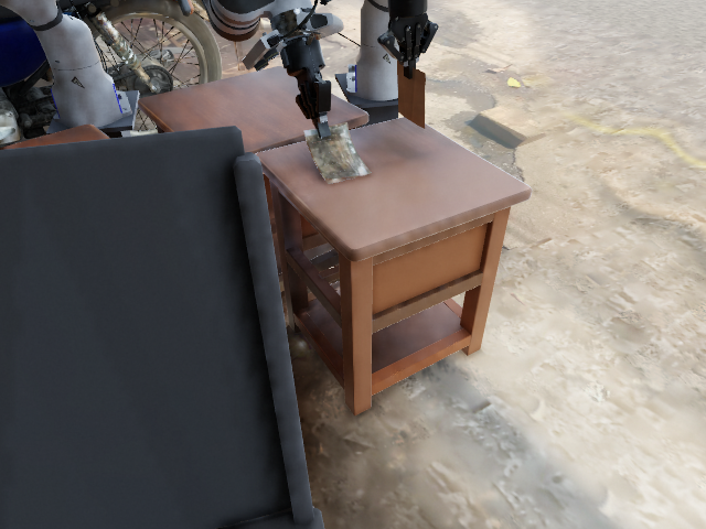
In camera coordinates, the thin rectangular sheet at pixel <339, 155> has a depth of 1.04 m.
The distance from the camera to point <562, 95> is 2.52 m.
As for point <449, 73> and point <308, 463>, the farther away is point <449, 73>.
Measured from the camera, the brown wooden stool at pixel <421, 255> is 1.00 m away.
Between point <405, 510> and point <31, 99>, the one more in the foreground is point <405, 510>.
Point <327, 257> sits 1.46 m from the camera.
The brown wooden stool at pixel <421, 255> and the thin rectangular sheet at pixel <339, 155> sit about 0.25 m from each other.
